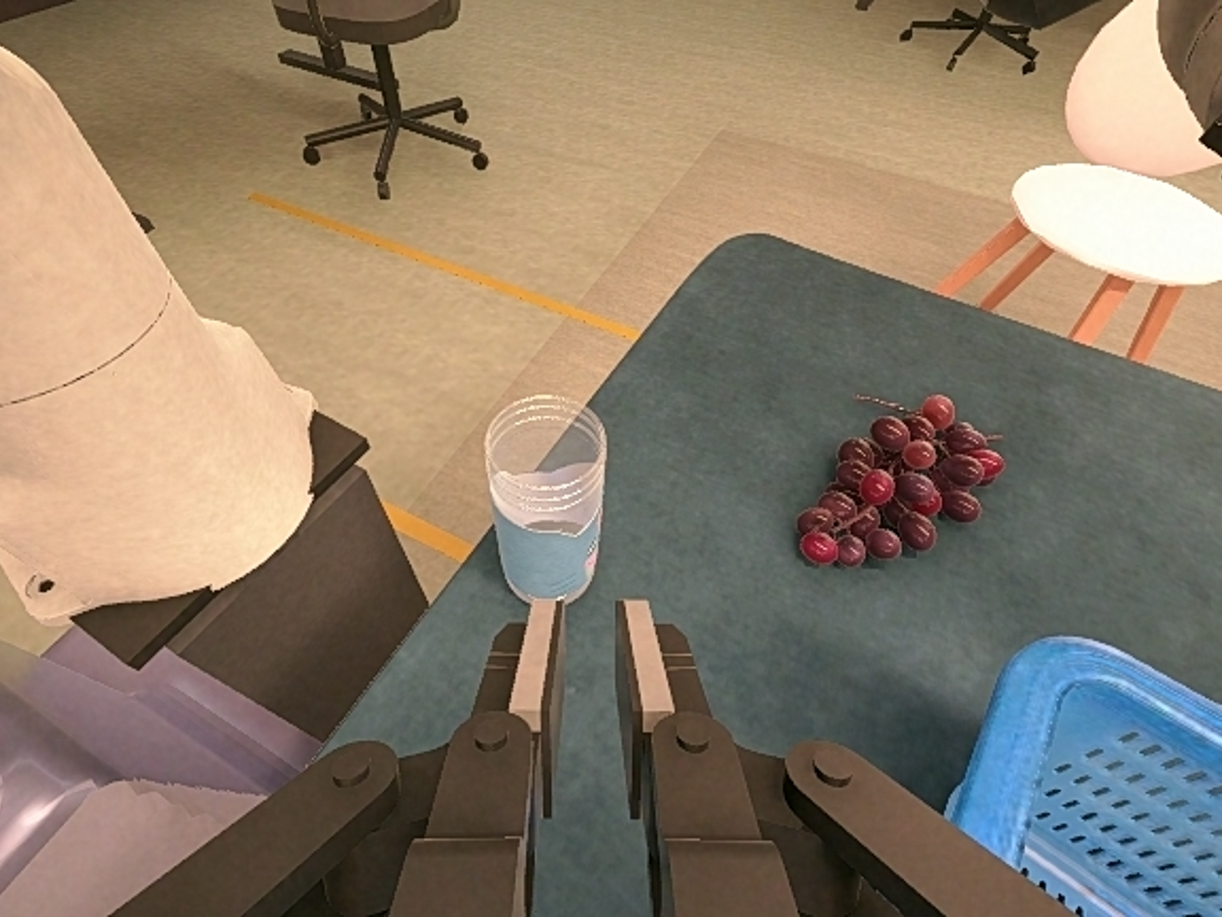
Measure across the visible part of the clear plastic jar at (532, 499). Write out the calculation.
Physical span ~ 5.1 cm
Edge pixels: (490, 499), (602, 499)
Apparent span = 602 - 490 = 112 px
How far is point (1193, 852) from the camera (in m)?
0.22
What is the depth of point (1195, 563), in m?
0.35
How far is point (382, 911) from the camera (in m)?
0.08
